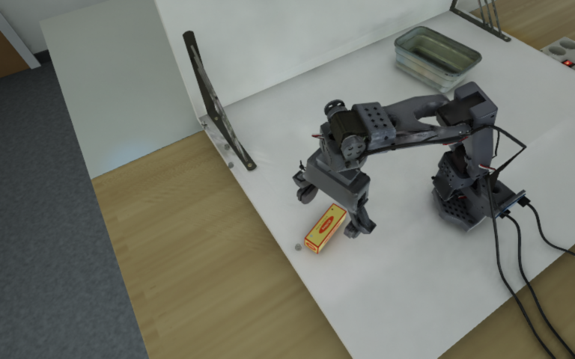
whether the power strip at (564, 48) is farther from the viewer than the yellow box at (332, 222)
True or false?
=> true
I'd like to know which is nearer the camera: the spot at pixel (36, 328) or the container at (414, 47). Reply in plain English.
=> In this photo, of the spot at pixel (36, 328) and the container at (414, 47), the one closer to the camera is the container at (414, 47).
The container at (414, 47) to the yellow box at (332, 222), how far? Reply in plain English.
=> The distance of the container at (414, 47) from the yellow box at (332, 222) is about 537 mm.
